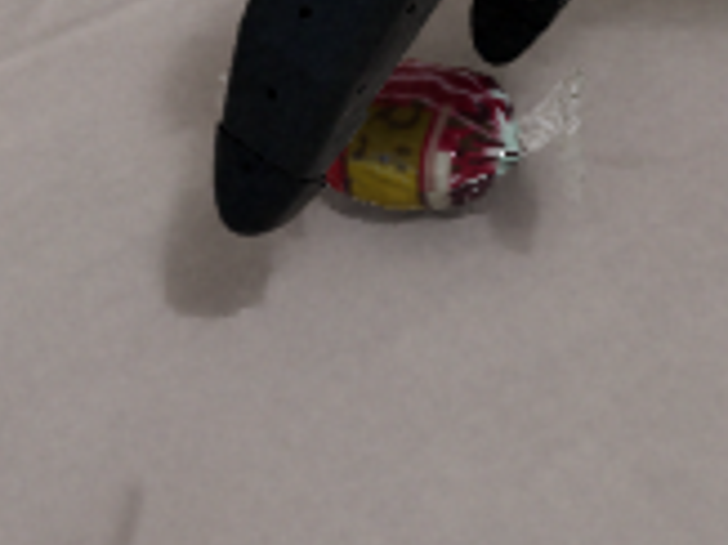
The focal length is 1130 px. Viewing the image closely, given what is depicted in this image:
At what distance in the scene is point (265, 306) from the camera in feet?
0.519

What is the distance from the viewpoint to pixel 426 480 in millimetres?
134

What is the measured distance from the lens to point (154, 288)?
0.163m

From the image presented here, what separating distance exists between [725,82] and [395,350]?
78 millimetres

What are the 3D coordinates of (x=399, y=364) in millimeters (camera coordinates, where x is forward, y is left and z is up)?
(148, -4, -11)

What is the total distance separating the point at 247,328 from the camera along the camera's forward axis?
15.5 centimetres

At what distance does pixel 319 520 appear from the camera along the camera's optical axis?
0.132m

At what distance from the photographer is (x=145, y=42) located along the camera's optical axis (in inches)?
8.50

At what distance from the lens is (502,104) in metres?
0.165

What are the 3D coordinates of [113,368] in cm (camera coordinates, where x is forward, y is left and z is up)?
(15.2, 3.4, -1.3)

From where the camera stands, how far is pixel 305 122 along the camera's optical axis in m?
0.117
